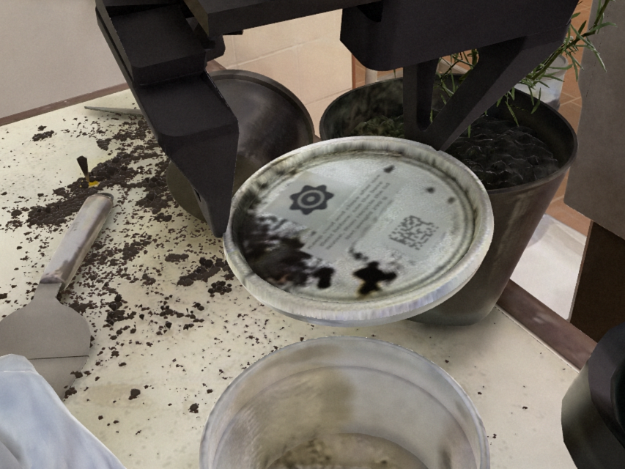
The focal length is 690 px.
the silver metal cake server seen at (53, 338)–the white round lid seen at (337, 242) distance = 24 cm
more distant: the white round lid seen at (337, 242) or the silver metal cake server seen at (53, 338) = the silver metal cake server
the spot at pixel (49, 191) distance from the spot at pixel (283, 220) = 37 cm
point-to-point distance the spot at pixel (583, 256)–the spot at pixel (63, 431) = 65 cm
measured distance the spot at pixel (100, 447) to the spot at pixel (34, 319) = 24 cm
